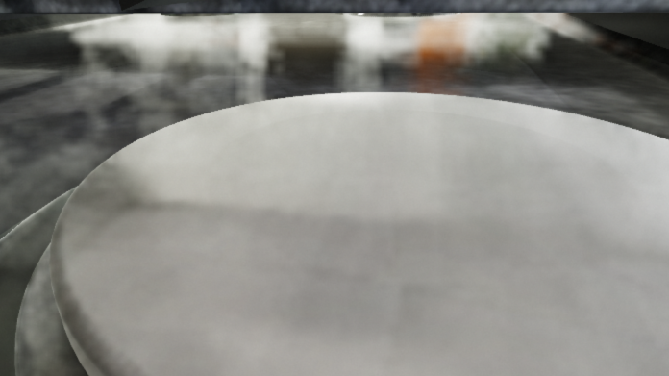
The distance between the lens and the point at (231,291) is 1.4 in.
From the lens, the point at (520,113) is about 3.3 in away.
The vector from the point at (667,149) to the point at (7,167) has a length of 5.3 in.
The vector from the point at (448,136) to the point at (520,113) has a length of 0.8 in.
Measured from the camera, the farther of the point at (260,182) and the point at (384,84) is the point at (384,84).
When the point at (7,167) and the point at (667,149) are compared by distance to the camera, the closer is the point at (667,149).
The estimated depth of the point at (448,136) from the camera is 2.8 in.
